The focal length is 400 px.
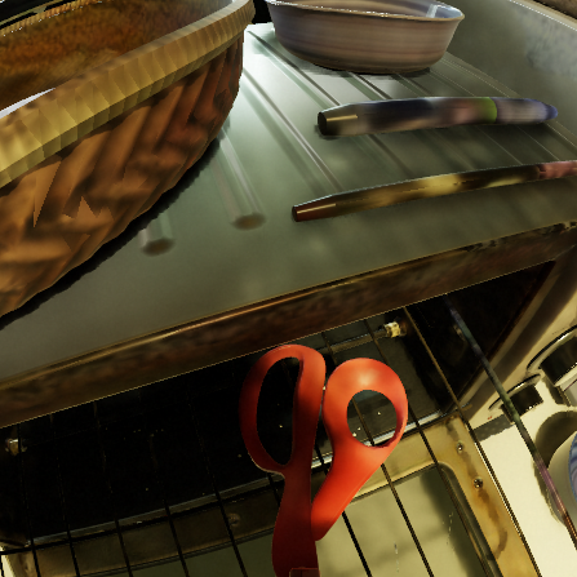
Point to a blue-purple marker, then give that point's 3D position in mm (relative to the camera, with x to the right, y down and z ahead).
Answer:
[470,112], at (79, -80, 155)

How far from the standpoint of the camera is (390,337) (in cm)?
29.8

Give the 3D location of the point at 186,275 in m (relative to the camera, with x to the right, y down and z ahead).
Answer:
(-0.028, -0.004, 0.106)

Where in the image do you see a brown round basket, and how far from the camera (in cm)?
[101, 98], 6.7 cm

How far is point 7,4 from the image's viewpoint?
0.281 m

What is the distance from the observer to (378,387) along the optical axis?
0.198 meters

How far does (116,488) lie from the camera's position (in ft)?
0.764

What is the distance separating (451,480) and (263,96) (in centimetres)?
26.1

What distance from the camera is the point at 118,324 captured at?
0.317 feet

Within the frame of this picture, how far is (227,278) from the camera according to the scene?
10.5 centimetres

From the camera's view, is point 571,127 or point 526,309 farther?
point 571,127

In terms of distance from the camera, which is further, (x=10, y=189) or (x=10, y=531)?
(x=10, y=531)

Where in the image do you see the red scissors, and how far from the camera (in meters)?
(324, 511), 0.157 meters

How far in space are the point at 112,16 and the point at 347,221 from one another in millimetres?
211

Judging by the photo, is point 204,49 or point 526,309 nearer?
point 204,49

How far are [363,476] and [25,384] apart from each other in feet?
0.472

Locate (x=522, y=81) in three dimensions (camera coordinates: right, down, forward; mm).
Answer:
(205, -192, 287)

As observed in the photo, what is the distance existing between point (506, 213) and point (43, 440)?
314mm

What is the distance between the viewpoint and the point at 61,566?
0.194 meters

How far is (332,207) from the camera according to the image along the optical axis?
116mm
